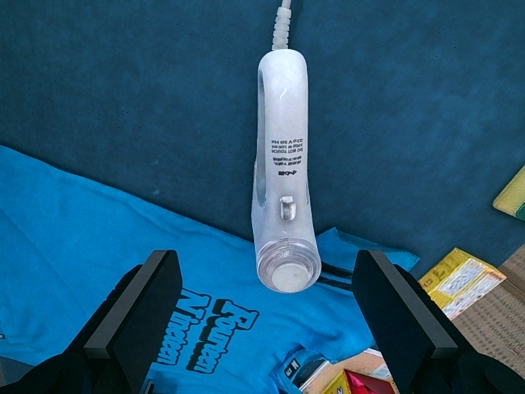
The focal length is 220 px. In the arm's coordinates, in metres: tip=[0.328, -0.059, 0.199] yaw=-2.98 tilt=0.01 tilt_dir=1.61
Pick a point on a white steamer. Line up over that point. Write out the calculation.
White steamer: pixel (286, 121)
Where the gripper would land: (264, 166)
Offset right in the image ≈ 0.014 m
Offset up in the image ≈ 0.046 m
Image right, in the arm's axes = (cos(yaw), sin(yaw)) = (cos(-2.98), sin(-2.98)) = (-0.987, -0.161)
Image up, in the arm's axes = (-sin(yaw), cos(yaw)) = (0.161, -0.987)
Move = offset right × image right + offset up × image up = 0.014 × (-0.987, -0.161) + 0.046 × (0.161, -0.987) = (-0.006, -0.048) m
New position = tip + move = (0.328, -0.059) + (-0.006, -0.048) = (0.322, -0.107) m
Distance to move = √((-0.006)² + (-0.048)²) = 0.048 m
Lined up before moving (within 0.02 m)? 0.048 ≥ 0.02, so no
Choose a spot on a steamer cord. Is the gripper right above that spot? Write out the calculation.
Steamer cord: pixel (281, 25)
Where the gripper would land: (264, 166)
Offset right in the image ≈ 0.012 m
Offset up in the image ≈ 0.107 m
Image right, in the arm's axes = (cos(yaw), sin(yaw)) = (cos(-2.98), sin(-2.98)) = (-0.987, -0.161)
Image up, in the arm's axes = (-sin(yaw), cos(yaw)) = (0.161, -0.987)
Move = offset right × image right + offset up × image up = 0.012 × (-0.987, -0.161) + 0.107 × (0.161, -0.987) = (0.005, -0.108) m
New position = tip + move = (0.328, -0.059) + (0.005, -0.108) = (0.333, -0.167) m
Distance to move = √(0.005² + (-0.108)²) = 0.108 m
Lined up (within 0.02 m)? 0.108 ≥ 0.02, so no
